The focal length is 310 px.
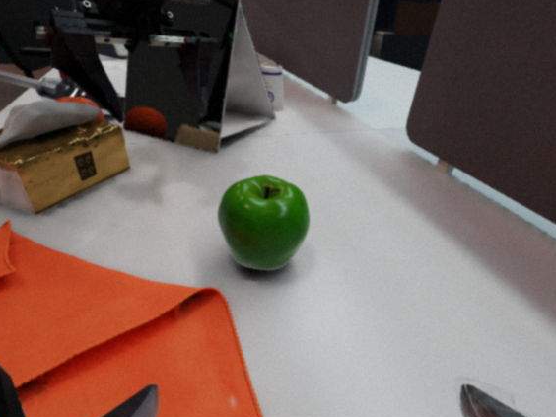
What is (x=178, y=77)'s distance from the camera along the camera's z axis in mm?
498

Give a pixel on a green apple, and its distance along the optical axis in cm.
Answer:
[248, 221], 24.3 cm

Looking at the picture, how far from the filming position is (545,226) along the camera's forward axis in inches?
14.88

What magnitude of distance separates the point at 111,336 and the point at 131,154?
1.113ft

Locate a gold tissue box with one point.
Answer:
(27, 168)

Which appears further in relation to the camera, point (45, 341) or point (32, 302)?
point (32, 302)

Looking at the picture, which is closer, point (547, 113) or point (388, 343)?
point (388, 343)

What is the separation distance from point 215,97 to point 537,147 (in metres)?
0.43

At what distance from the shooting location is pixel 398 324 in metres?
0.25

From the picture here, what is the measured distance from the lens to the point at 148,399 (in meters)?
0.08

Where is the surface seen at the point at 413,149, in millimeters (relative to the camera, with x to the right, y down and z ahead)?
(252, -110, 571)

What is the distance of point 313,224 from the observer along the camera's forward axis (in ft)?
1.17

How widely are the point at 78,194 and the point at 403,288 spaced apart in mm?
375

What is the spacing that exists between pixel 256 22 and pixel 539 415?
4.635 feet

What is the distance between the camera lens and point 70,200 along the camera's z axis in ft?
1.21

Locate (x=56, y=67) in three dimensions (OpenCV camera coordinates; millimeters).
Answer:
(-208, -133, 304)

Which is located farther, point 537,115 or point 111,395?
point 537,115

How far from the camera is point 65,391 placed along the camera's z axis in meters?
0.19

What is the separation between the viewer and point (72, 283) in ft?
0.84
